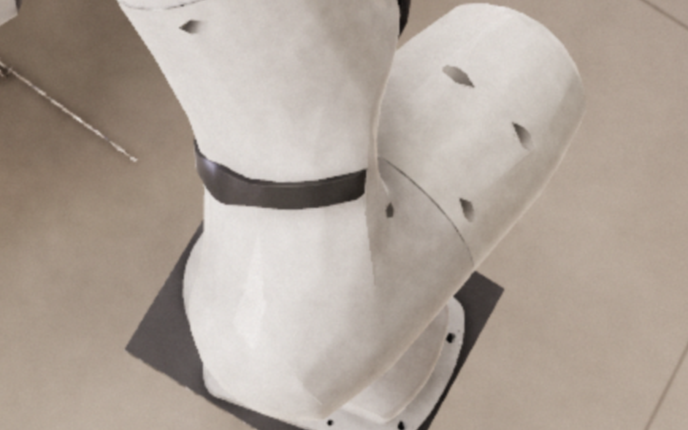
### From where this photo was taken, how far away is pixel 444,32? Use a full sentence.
The depth of pixel 444,32 is 68.7 centimetres.

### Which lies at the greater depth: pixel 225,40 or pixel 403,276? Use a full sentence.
Of pixel 225,40 and pixel 403,276, the one sitting further away is pixel 403,276.

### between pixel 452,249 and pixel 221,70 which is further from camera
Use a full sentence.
Of the pair pixel 452,249 and pixel 221,70, the one farther out is pixel 452,249.

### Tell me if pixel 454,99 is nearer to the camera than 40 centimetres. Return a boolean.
false

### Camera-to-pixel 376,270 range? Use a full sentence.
From the viewpoint of this photo, pixel 376,270 is 62.1 centimetres away.

